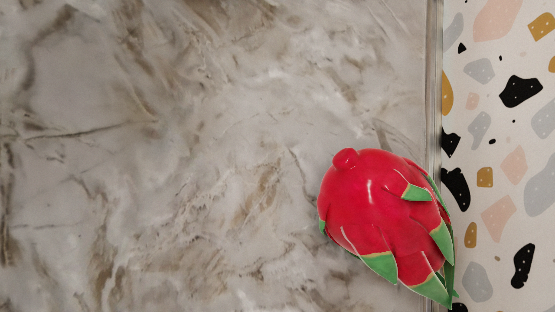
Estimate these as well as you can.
**Does pixel [138, 53] lie beyond 60 cm of the camera?**
no

**farther from camera: pixel [477, 153] or the red dragon fruit located at [386, 228]?**
pixel [477, 153]

**Let me know the depth of pixel [119, 117]. In centimeters, please.**
36.4 cm

**Is it the case that pixel [508, 281] lies farther from the camera than pixel [90, 98]?**
yes

**Would you say pixel [90, 112] or pixel [275, 194] is farther from the camera?**
pixel [275, 194]

**Give an estimate of the distance between the red dragon fruit located at [386, 228] and pixel [275, 194]. In centimeters, please.**
9.9 cm

